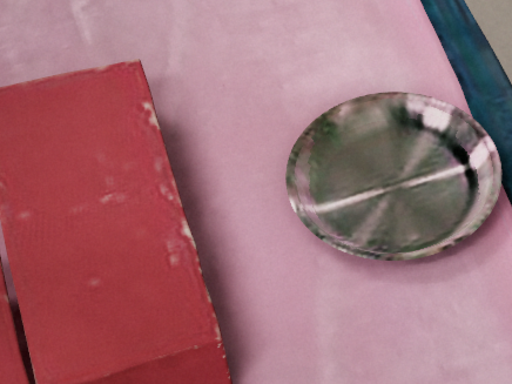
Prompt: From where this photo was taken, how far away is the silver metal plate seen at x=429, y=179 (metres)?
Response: 1.26

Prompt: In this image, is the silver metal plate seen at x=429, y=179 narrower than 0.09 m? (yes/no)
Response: no

